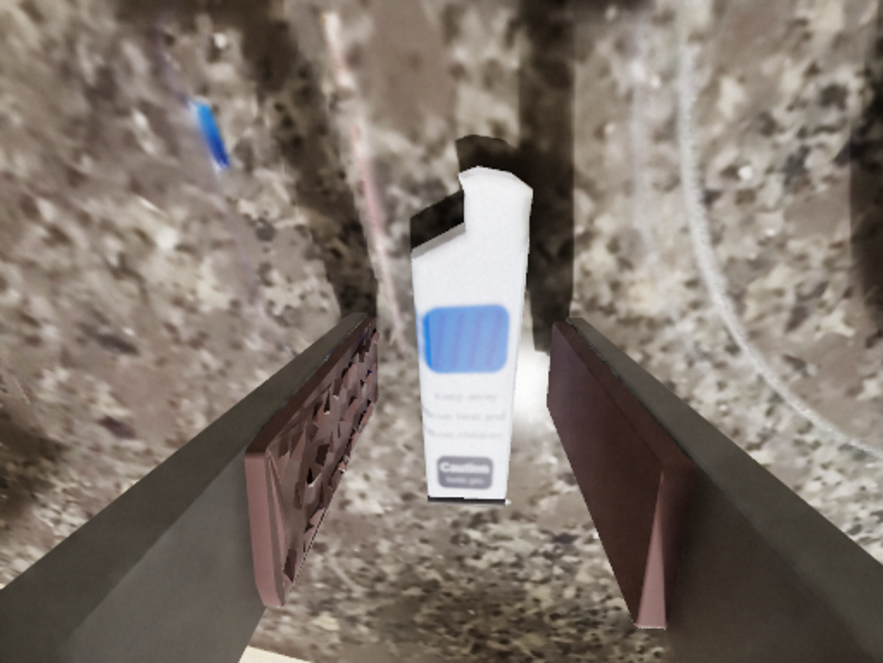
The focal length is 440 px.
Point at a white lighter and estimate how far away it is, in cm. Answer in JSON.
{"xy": [464, 468], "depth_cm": 10.6}
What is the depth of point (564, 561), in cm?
13.4
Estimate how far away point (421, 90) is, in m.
0.083
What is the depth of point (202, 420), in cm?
11.9
